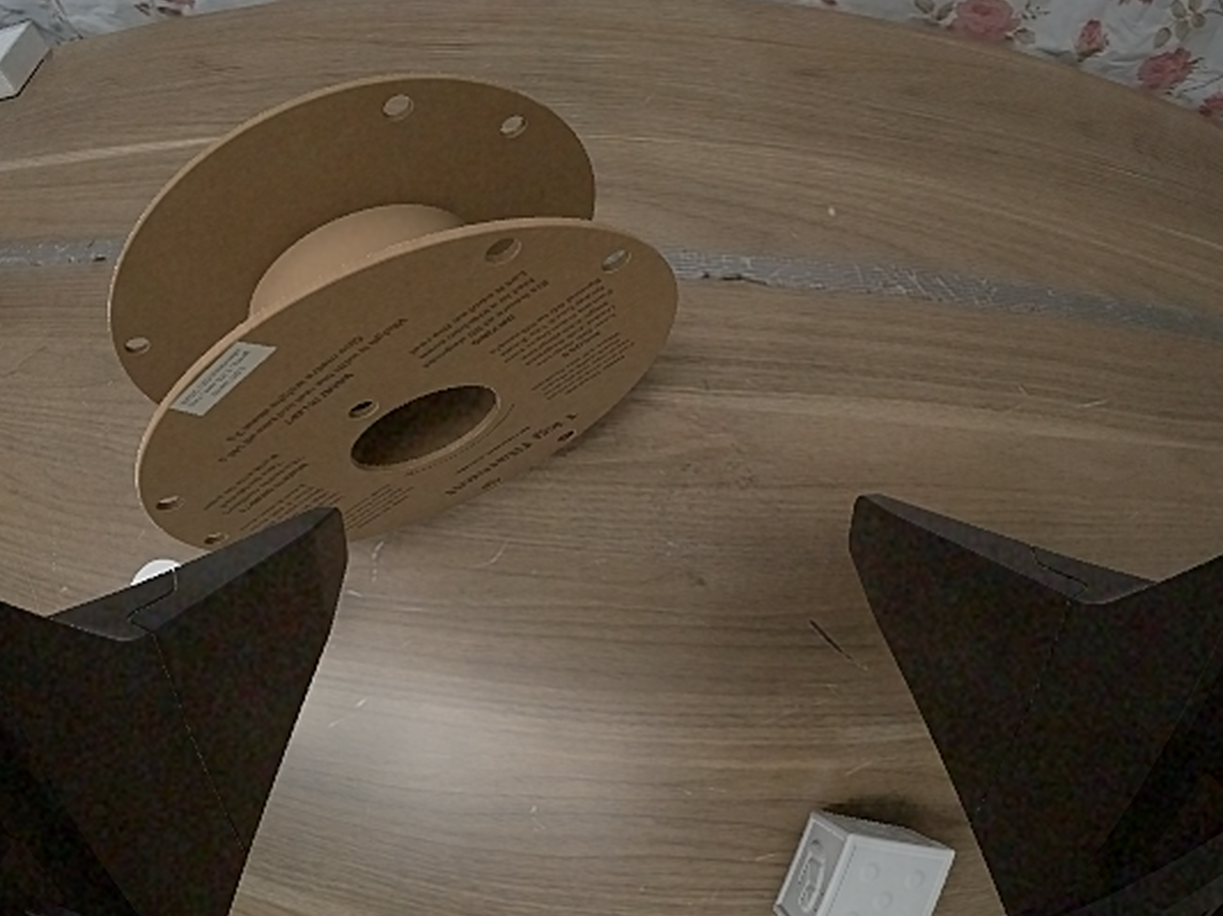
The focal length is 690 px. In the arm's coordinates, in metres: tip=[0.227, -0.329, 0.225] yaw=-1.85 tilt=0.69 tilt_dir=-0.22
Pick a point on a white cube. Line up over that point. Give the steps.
White cube: pixel (882, 880)
Going straight down, the gripper lands at: (595, 616)
Error right in the image ≈ 0.113 m
Error up in the image ≈ -0.124 m
Image right, in the arm's axes = (cos(yaw), sin(yaw)) = (cos(-1.85), sin(-1.85)) = (-0.276, -0.961)
Image up, in the arm's axes = (-sin(yaw), cos(yaw)) = (0.961, -0.276)
Move = error right × image right + error up × image up = 0.113 × (-0.276, -0.961) + (-0.124) × (0.961, -0.276) = (-0.150, -0.074) m
New position = tip + move = (0.227, -0.329) + (-0.150, -0.074) = (0.077, -0.403) m
Distance to move = √((-0.150)² + (-0.074)²) = 0.167 m
Already lined up (within 0.02 m)? 0.167 ≥ 0.02, so no
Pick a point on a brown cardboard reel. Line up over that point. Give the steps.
Brown cardboard reel: pixel (379, 274)
Going straight down, the gripper lands at: (595, 616)
Error right in the image ≈ -0.047 m
Error up in the image ≈ 0.062 m
Image right, in the arm's axes = (cos(yaw), sin(yaw)) = (cos(-1.85), sin(-1.85)) = (-0.276, -0.961)
Image up, in the arm's axes = (-sin(yaw), cos(yaw)) = (0.961, -0.276)
Move = error right × image right + error up × image up = -0.047 × (-0.276, -0.961) + 0.062 × (0.961, -0.276) = (0.073, 0.028) m
New position = tip + move = (0.227, -0.329) + (0.073, 0.028) = (0.300, -0.301) m
Distance to move = √(0.073² + 0.028²) = 0.078 m
Already lined up (within 0.02 m)? 0.078 ≥ 0.02, so no
